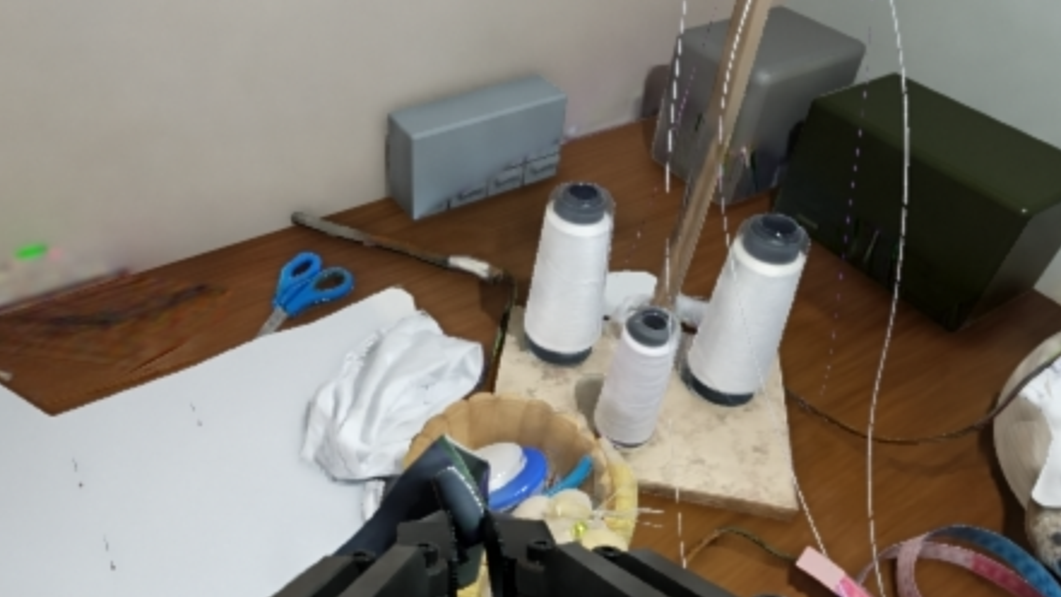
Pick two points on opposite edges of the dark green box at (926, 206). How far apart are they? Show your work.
True size: about 20.3 cm
Endpoints: (885, 289), (976, 108)
Size in pixels = sqrt((976 - 885)^2 + (289 - 108)^2) = 203 px
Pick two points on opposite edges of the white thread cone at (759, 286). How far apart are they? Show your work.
True size: about 17.2 cm
Endpoints: (713, 404), (788, 216)
Size in pixels = sqrt((788 - 713)^2 + (404 - 216)^2) = 202 px
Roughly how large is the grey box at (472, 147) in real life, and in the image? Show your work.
True size: about 21.0 cm
Endpoints: (390, 169), (562, 124)
Size in pixels = sqrt((562 - 390)^2 + (169 - 124)^2) = 178 px
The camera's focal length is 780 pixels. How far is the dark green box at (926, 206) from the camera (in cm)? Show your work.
Distance = focal length * true size / size in pixels = 780 * 20.3 / 203 = 78.0 cm
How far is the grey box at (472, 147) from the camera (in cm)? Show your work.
Distance = focal length * true size / size in pixels = 780 * 21.0 / 178 = 92.0 cm
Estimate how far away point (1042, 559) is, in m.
0.56
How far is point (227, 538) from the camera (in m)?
0.59
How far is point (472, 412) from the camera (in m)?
0.59
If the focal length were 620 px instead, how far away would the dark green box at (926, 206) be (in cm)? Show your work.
Distance = focal length * true size / size in pixels = 620 * 20.3 / 203 = 62.0 cm
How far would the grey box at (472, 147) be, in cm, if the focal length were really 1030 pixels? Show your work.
Distance = focal length * true size / size in pixels = 1030 * 21.0 / 178 = 121.5 cm
